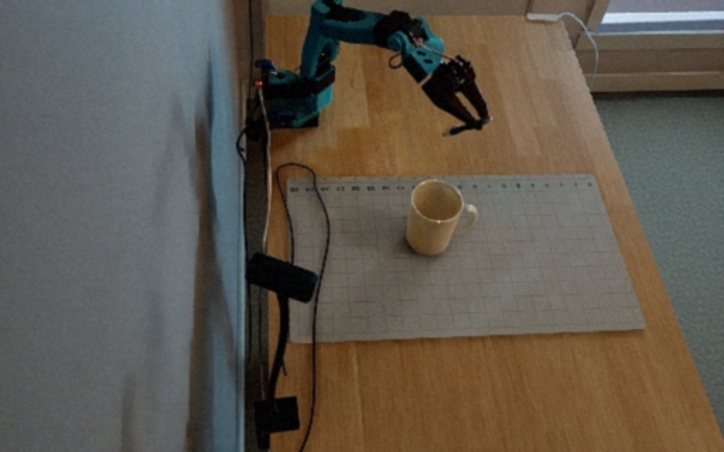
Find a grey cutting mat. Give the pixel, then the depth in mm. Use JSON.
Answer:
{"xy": [546, 230], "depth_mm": 1155}

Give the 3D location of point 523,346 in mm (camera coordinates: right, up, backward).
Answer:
(237, -177, -1032)

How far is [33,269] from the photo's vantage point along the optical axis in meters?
0.41

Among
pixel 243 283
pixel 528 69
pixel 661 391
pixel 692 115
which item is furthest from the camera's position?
pixel 692 115

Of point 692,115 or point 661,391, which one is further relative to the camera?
point 692,115

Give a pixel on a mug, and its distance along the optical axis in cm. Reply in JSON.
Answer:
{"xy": [429, 206], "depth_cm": 111.6}

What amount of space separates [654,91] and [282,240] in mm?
2087

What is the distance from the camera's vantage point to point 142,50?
0.75 meters

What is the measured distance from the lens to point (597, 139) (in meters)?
1.29

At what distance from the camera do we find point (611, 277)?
1.11 meters

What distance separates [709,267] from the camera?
7.317ft

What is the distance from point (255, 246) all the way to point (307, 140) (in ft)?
3.25

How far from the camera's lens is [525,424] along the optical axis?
963mm

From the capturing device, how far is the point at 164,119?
88.0 centimetres

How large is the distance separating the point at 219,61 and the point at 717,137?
186.2 cm

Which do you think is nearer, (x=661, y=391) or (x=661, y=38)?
(x=661, y=391)

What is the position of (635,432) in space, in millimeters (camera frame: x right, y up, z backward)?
(375, -284, -967)

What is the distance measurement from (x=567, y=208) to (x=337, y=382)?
19.59 inches

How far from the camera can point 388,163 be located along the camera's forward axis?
1.22m
